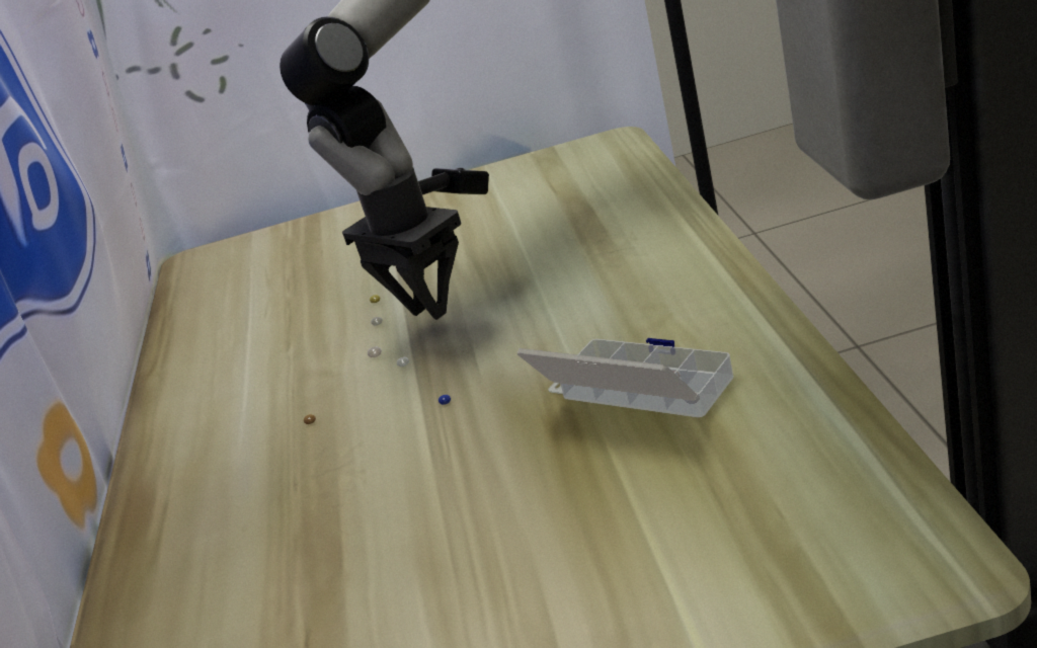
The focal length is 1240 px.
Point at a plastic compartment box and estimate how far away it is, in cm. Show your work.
Pixel: (618, 380)
Edge pixels: (518, 355), (728, 384)
Size in the image = √((728 - 518)² + (384 - 355)²) = 212 px
Real size ≈ 17.2 cm
Distance = focal length · real size / size in the image = 1240 · 17.2 / 212 = 100.6 cm
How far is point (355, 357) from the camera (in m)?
1.215
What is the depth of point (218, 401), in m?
1.203
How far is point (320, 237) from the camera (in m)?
1.517
